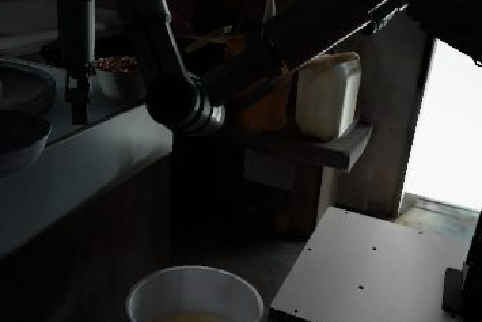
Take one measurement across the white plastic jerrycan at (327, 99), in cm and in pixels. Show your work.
Real size: about 27.7 cm
Edge pixels: (324, 138), (330, 66)
Size in the image = sqrt((330 - 324)^2 + (138 - 66)^2) = 72 px
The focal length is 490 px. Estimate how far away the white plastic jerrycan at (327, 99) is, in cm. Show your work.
Depth = focal length * real size / size in the image = 490 * 27.7 / 72 = 188.5 cm
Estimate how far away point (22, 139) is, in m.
0.920
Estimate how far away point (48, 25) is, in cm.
201.9
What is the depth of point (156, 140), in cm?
131.7
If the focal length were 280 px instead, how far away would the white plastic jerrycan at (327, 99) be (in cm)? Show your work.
Depth = focal length * real size / size in the image = 280 * 27.7 / 72 = 107.7 cm
